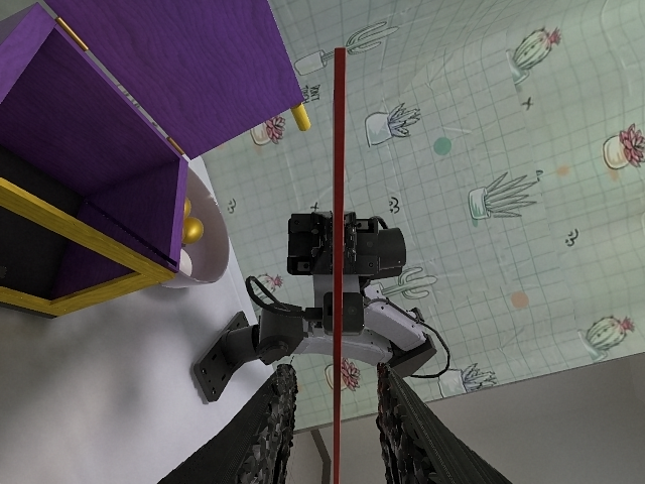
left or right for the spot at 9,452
Left, I think.
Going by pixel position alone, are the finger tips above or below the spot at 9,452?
In the image, the finger tips are above the spot at 9,452.
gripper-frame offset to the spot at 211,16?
11.1 centimeters left, 17.1 centimeters up and 23.4 centimeters forward from the fingertips.
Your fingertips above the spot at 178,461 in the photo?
Yes.
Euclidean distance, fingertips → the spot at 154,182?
I'd put it at 32.7 centimeters.
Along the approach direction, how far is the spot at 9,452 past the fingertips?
8.0 centimeters forward.
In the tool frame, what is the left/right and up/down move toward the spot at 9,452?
The sideways and vertical offset from the gripper's axis to the spot at 9,452 is 25.8 centimeters left and 16.5 centimeters down.
